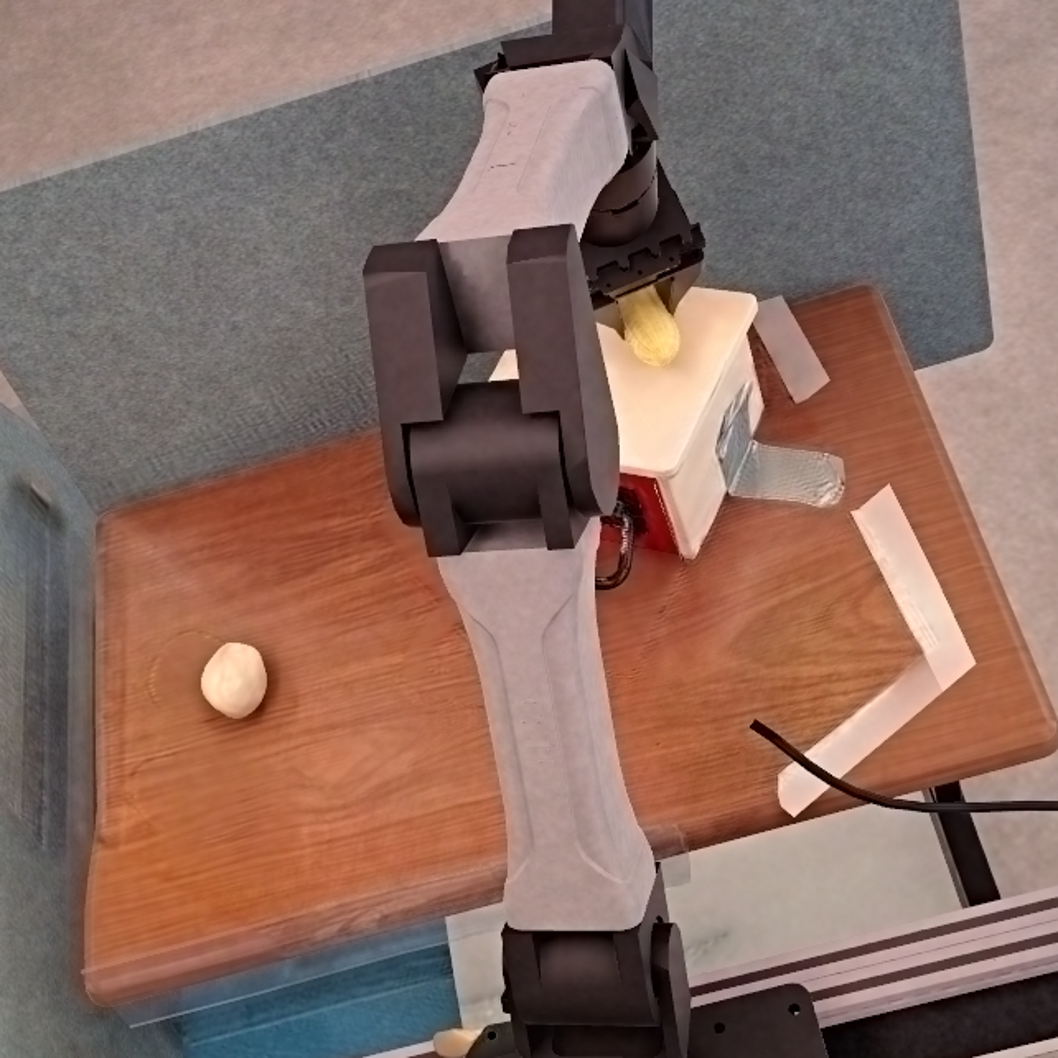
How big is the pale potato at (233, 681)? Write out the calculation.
True size: about 4.7 cm
Edges: (217, 708), (255, 648)
Size in pixels = sqrt((255 - 217)^2 + (708 - 648)^2) = 71 px
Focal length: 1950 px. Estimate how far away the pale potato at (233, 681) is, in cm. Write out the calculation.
Depth = focal length * true size / size in pixels = 1950 * 4.7 / 71 = 129.1 cm
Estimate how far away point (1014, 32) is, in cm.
250.2
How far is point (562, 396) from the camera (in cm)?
80.7
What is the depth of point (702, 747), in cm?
116.9
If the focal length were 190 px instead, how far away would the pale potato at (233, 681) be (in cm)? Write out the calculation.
Depth = focal length * true size / size in pixels = 190 * 4.7 / 71 = 12.6 cm
